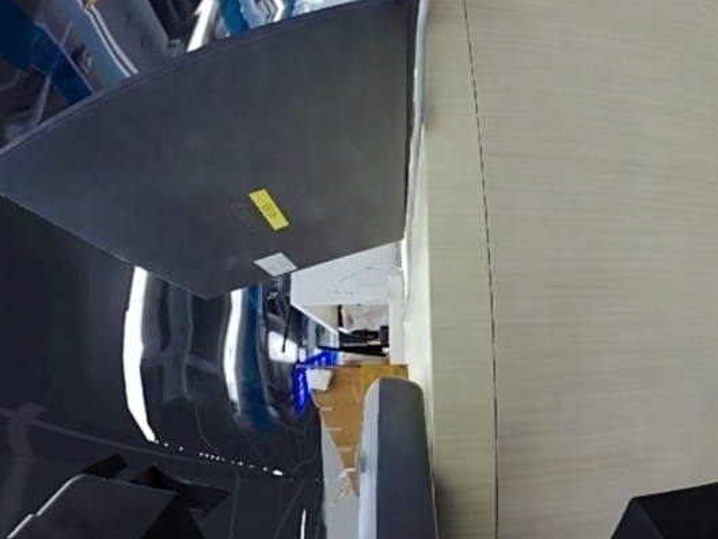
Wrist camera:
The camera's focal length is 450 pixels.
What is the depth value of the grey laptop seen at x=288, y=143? about 27.1 centimeters
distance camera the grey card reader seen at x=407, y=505 about 14.0 centimeters
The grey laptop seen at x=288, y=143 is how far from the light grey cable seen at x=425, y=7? about 13.7 centimeters
